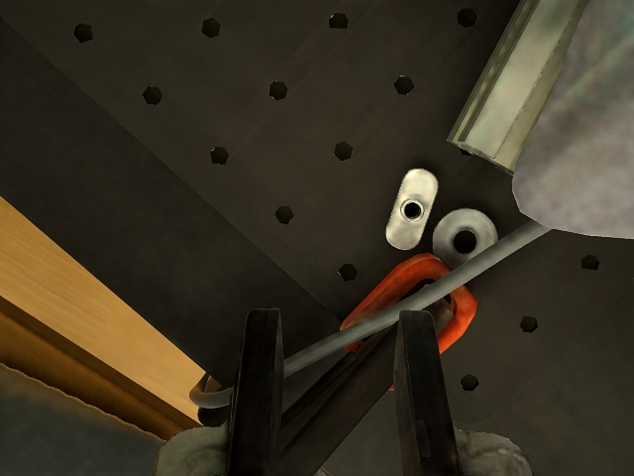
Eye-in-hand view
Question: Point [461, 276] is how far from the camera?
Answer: 7.3 inches

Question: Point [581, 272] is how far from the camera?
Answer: 8.1 inches

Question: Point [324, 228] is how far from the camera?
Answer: 8.0 inches

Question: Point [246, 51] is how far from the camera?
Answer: 7.7 inches

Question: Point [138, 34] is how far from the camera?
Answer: 7.7 inches

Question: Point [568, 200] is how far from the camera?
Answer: 3.0 inches

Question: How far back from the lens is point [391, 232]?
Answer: 7.9 inches

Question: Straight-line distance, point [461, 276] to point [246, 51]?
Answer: 3.4 inches

